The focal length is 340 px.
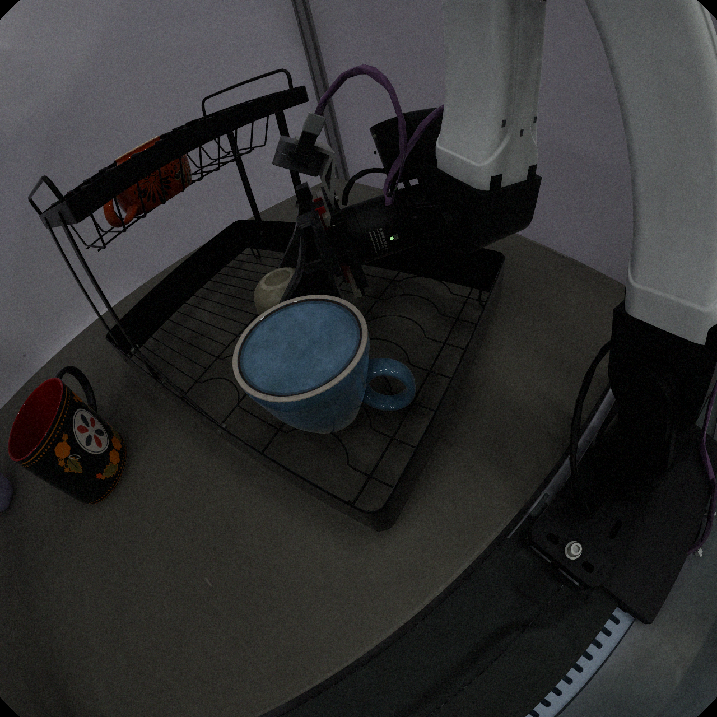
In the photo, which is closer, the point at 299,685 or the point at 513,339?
the point at 299,685

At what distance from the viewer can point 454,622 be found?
17.6 centimetres

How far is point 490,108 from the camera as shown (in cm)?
14.9

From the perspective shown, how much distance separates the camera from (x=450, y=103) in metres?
0.171

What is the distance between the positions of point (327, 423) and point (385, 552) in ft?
0.354

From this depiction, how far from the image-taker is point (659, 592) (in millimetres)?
133

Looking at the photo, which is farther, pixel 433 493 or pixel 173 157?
pixel 433 493

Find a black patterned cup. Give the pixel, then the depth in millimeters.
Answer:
(94, 470), 265 millimeters

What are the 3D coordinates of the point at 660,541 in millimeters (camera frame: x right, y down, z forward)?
(228, 138, 157)

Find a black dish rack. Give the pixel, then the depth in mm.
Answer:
(474, 264), 335 mm

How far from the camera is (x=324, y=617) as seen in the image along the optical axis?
0.645 ft

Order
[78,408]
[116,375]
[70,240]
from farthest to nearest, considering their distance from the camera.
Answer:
[116,375]
[78,408]
[70,240]

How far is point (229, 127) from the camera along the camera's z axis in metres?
0.213

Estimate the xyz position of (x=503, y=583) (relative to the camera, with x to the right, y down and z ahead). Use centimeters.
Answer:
(10.1, 15.7, 18.6)

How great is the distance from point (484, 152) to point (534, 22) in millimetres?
93

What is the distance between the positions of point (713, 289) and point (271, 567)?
0.323 metres

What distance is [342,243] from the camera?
27.3cm

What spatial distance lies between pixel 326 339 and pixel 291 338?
0.084 ft

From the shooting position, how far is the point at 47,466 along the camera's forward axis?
8.58 inches
